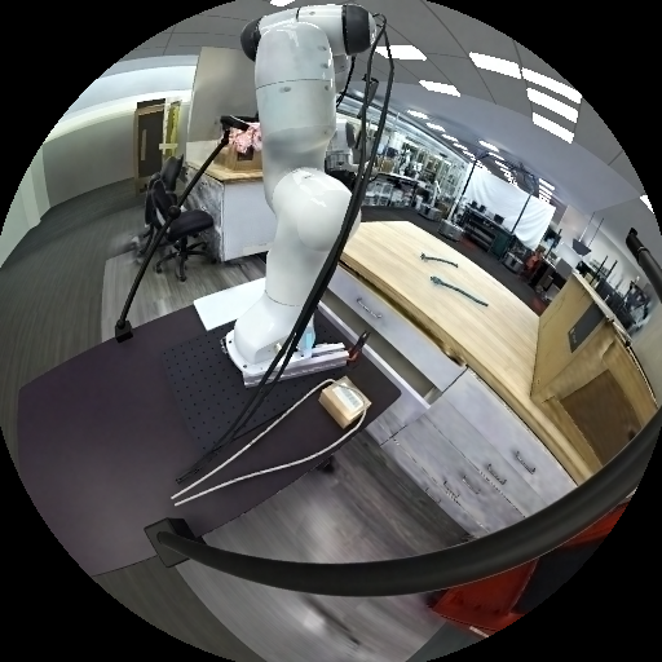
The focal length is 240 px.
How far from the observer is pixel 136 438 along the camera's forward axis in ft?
1.180

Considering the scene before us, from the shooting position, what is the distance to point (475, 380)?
0.590m

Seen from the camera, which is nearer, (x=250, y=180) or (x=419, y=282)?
(x=419, y=282)

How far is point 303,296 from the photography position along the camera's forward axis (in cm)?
44.4

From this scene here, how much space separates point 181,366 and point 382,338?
2.494ft

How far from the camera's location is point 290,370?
0.529m

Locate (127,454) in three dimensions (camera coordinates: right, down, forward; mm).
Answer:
(-441, 267, 328)

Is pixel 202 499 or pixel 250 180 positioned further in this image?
pixel 250 180

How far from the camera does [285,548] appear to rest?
732mm

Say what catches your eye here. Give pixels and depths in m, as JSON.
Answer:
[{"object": "drawer", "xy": [466, 516], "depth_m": 0.759}, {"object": "small carton", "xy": [344, 413], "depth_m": 0.484}]

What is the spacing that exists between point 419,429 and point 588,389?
2.100 ft

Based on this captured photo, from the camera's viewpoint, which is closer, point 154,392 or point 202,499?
point 202,499

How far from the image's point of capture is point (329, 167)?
63.5cm

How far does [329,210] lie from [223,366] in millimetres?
446

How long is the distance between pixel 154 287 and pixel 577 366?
2.576 meters

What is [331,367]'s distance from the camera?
0.598 meters

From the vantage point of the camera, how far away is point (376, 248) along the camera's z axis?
90.9 cm

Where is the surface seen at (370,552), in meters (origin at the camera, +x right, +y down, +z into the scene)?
(0.189, 1.061, 0.771)
